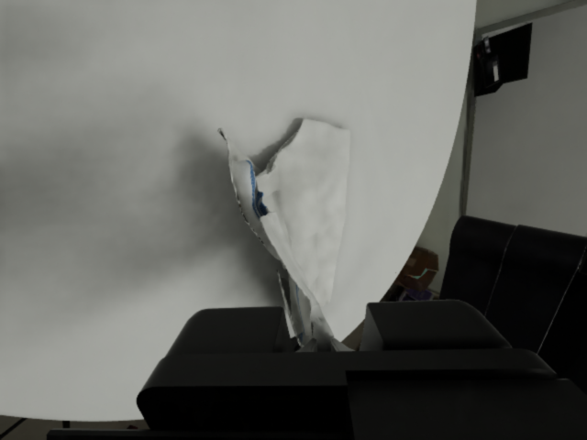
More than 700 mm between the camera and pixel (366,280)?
No.

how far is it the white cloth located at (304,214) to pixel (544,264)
About 188 mm.

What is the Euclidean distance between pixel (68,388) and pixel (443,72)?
About 697 mm.

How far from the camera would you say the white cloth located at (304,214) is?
About 263 mm.

